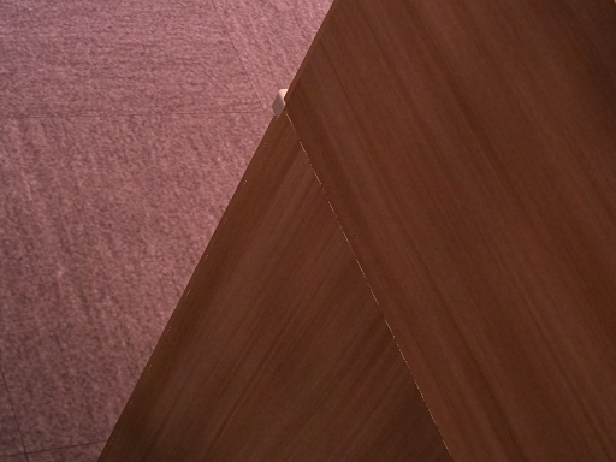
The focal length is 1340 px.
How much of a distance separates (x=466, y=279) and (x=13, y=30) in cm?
122.4

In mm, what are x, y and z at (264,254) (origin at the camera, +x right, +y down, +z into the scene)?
(-35, 19, 1071)

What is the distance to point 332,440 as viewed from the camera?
3.278 ft

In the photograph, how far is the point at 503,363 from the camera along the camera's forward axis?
0.82 metres

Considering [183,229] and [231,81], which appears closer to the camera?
[183,229]

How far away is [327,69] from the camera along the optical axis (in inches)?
38.21

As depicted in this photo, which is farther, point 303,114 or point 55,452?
point 55,452

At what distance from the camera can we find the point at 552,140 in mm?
768

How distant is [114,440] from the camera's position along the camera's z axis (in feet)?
4.49

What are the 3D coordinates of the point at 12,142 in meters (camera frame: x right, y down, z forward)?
(-0.390, -0.117, 1.775)

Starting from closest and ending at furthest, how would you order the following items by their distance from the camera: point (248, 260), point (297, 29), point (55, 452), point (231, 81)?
point (248, 260), point (55, 452), point (231, 81), point (297, 29)

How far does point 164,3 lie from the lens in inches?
81.61

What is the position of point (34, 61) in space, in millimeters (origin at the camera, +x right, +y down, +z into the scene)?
(-384, -237, 1885)

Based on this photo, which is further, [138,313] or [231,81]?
[231,81]

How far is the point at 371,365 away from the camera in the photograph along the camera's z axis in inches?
37.29

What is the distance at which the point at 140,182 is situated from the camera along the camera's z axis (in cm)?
181.5

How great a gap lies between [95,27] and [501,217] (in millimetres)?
1277

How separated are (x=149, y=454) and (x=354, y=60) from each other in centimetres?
52.1

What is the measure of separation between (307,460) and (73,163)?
2.831 feet

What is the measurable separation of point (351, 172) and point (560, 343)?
237 mm

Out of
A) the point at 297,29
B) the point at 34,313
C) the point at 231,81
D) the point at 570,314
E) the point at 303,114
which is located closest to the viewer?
the point at 570,314

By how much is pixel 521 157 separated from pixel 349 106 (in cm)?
18.9

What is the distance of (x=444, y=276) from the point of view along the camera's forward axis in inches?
34.08
